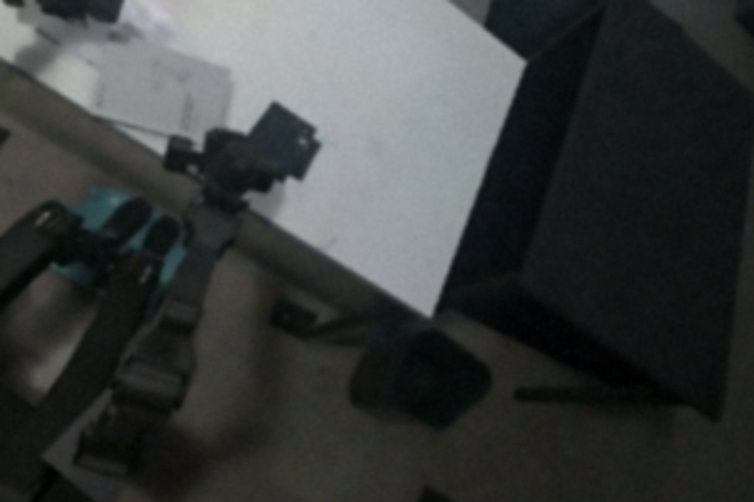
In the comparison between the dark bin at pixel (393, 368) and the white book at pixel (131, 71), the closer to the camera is the white book.
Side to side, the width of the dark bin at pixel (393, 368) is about 0.4 m.
